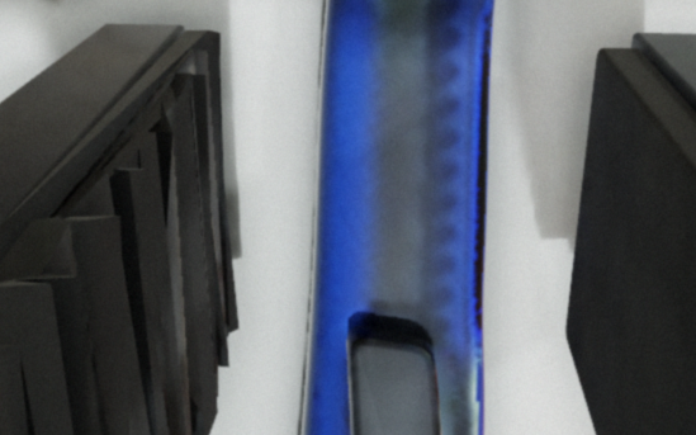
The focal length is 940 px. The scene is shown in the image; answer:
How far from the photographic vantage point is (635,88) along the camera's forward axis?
6.4 cm

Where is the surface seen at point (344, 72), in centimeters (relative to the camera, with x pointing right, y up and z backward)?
(0.0, 1.3, -8.2)

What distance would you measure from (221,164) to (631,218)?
3.3 centimetres

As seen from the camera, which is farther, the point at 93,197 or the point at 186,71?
the point at 186,71

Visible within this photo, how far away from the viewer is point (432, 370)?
84 mm

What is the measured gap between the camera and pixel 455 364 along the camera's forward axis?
86 mm

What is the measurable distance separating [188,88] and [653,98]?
3.1 cm

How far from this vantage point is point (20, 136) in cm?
5.2

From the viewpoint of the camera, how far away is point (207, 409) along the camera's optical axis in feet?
0.237

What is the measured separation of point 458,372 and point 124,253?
4.3 centimetres

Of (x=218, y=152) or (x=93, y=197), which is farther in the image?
(x=218, y=152)

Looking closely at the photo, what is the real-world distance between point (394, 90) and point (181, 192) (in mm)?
25

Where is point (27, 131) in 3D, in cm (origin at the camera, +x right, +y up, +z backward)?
(-1.8, 0.5, -5.3)

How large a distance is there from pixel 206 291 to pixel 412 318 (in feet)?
0.076

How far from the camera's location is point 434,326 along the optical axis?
0.281 ft

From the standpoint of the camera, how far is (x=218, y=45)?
7.6 cm

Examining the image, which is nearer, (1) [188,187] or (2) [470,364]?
(1) [188,187]

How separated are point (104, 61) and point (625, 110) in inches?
1.44

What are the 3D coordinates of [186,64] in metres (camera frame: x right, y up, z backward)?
(-0.011, 0.011, -0.067)

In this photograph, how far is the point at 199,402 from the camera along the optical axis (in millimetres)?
71

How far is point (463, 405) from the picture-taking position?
0.285 feet
